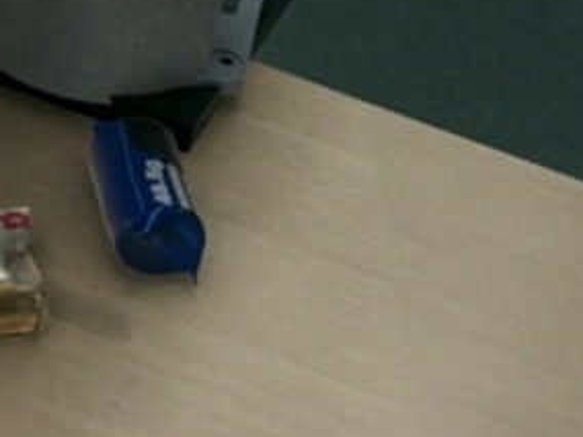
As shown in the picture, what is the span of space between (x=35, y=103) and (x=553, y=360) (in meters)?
0.318

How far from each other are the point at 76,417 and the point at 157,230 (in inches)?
4.38

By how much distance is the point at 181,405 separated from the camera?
3.183 ft

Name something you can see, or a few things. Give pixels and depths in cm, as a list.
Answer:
- blue snack packet (130,181): 103.3 cm

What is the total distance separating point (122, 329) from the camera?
3.295 ft

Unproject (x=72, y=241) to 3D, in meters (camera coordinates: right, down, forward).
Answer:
(-0.111, 0.012, 1.051)

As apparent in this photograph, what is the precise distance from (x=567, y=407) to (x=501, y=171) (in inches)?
7.91

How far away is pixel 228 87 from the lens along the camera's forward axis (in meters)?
1.160

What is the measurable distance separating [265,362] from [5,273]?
5.39 inches

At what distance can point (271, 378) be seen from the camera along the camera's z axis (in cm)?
100.0

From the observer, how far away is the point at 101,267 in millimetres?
1039

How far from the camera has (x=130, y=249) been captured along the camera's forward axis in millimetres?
1023

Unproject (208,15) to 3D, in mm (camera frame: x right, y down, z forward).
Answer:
(-45, -111, 1130)

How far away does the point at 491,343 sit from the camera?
1060 millimetres

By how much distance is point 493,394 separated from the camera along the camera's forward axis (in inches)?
40.45
